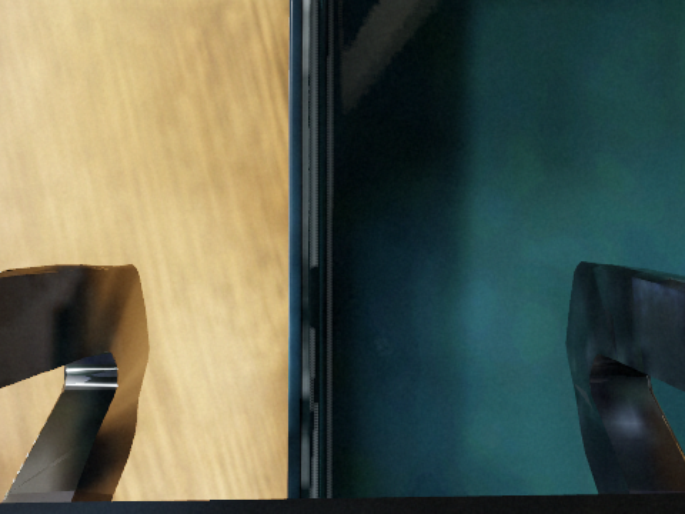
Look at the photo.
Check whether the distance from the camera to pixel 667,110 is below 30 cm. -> yes
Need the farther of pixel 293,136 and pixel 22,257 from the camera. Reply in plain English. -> pixel 22,257
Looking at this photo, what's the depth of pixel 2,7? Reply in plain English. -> I'd say 12.7 cm.
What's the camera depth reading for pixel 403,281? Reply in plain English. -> Roughly 12.8 cm from the viewpoint.
